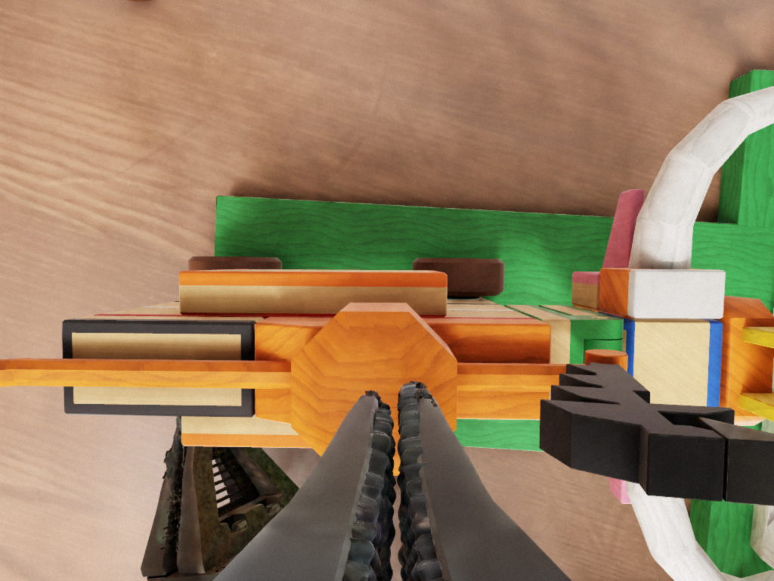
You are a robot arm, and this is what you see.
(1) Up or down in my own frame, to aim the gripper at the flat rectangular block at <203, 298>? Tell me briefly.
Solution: Shift down.
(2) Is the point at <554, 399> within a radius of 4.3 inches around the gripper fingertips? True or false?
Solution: true
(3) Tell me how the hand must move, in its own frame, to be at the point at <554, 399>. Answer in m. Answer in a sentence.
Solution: It's 0.038 metres right, 0.013 metres down and 0.022 metres forward in the gripper's frame.
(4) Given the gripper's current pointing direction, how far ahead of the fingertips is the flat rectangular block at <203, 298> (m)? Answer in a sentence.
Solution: The flat rectangular block at <203, 298> lies ahead of the gripper tips, along the gripper axis, by 0.080 metres.
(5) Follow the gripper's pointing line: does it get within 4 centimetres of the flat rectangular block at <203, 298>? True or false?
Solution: false
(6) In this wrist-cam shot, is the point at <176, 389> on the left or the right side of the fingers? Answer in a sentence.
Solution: To reach the point at <176, 389>, the hand has to go left.
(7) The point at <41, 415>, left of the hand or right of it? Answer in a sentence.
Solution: The lateral correction needed for the point at <41, 415> is to the left.
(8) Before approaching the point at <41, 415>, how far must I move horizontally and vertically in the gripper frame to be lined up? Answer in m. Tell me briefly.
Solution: Move 0.247 metres left and 0.182 metres down.
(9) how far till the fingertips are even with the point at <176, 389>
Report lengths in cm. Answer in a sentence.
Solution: The remaining forward travel before the fingers are even with the point at <176, 389> is 5.3 centimetres.
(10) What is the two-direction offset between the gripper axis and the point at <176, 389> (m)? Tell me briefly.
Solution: It's 0.072 metres left and 0.041 metres down.
